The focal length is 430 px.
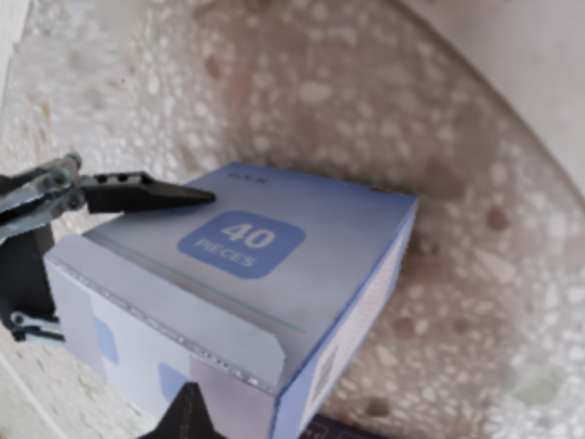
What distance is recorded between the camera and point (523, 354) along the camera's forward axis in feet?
0.703

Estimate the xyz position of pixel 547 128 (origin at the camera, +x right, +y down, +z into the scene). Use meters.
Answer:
(0.117, -0.042, 0.172)

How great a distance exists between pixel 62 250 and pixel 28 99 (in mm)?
285

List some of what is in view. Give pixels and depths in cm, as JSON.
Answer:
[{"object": "small blue cardboard box", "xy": [261, 285], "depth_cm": 14.9}]

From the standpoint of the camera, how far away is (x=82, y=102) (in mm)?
312

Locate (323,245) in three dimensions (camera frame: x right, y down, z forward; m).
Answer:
(0.012, 0.010, 0.173)

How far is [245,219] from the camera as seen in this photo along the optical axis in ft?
0.618

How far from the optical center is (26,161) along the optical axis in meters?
0.392

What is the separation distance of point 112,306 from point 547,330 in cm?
21.5

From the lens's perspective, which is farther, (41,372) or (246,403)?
(41,372)

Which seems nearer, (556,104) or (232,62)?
(556,104)

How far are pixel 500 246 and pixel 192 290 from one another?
153 millimetres

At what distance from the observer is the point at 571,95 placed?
161 mm

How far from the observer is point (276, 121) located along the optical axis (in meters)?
0.239

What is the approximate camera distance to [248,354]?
11.8 cm

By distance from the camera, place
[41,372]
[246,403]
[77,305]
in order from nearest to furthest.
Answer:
[246,403]
[77,305]
[41,372]

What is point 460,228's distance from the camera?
211 mm

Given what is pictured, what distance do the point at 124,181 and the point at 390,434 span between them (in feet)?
0.824
